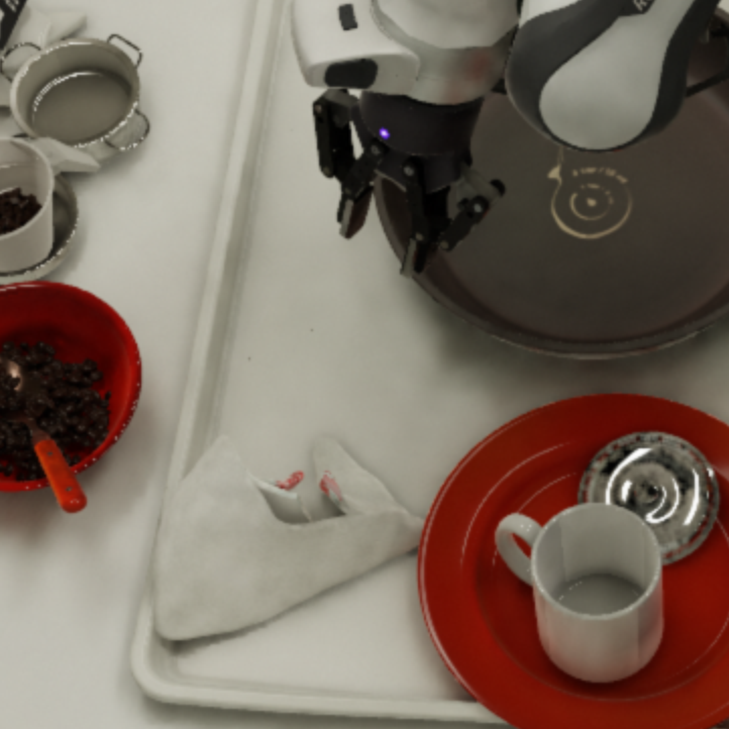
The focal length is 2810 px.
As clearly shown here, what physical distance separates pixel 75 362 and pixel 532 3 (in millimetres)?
548

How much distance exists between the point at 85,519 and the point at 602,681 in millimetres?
376

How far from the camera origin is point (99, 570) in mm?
1915

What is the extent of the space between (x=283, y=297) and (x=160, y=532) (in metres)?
0.224

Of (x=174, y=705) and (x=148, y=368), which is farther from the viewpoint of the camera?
(x=148, y=368)

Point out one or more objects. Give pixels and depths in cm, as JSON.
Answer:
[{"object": "metal container", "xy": [49, 95], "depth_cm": 209.6}, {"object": "red bowl", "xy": [25, 311], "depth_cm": 197.7}]

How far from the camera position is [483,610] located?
1855 millimetres

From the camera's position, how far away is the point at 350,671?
1.858m

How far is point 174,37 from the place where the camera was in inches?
83.65

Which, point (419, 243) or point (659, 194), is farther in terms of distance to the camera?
point (659, 194)

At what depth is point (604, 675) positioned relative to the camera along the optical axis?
5.956ft

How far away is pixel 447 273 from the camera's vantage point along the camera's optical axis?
6.524ft

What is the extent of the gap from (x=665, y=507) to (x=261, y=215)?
0.380 meters

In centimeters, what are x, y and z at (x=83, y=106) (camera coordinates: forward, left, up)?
(208.9, 20.9, 19.3)

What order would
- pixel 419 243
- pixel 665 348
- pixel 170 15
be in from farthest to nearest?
pixel 170 15
pixel 665 348
pixel 419 243

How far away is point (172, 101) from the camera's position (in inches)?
82.52

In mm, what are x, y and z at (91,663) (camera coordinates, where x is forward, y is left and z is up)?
(1883, 182, -199)

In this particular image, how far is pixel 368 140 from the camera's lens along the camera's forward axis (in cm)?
176.6
